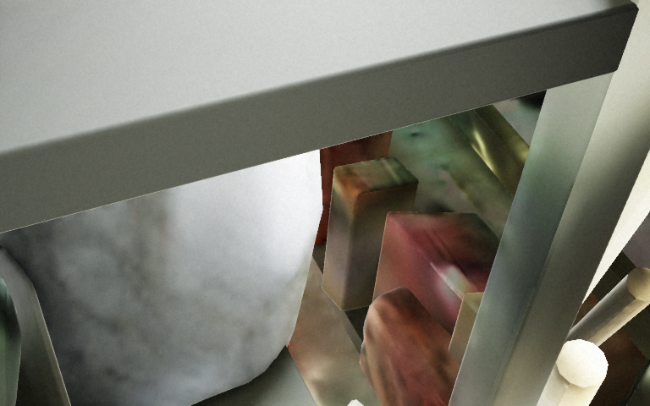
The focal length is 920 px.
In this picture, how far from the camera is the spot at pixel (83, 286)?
Approximately 672 millimeters.
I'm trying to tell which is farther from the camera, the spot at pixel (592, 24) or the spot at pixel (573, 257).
The spot at pixel (573, 257).
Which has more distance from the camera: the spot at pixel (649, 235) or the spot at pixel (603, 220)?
The spot at pixel (649, 235).
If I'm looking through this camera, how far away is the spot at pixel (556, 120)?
Approximately 349 millimeters.
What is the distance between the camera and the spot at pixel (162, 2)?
Approximately 276 millimeters.
